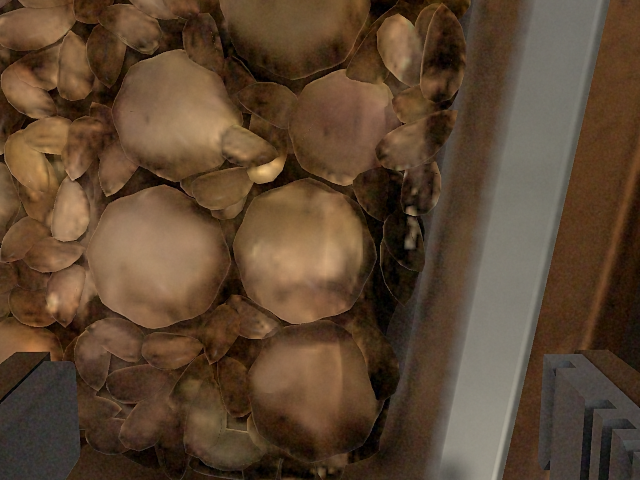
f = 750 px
Farther one, the spot at (365, 236) or the spot at (545, 333)?
=> The spot at (545, 333) is further away.
Give me the difference in range between the spot at (85, 120) and the spot at (593, 411), the first being farther. I need it in inches.
=> 7.4 in behind.
What's the distance between the spot at (545, 333) and the spot at (85, 120)? I need it in inches.
=> 7.5 in or so.
Is the spot at (56, 465) further away from the camera than the spot at (623, 88)?
=> no
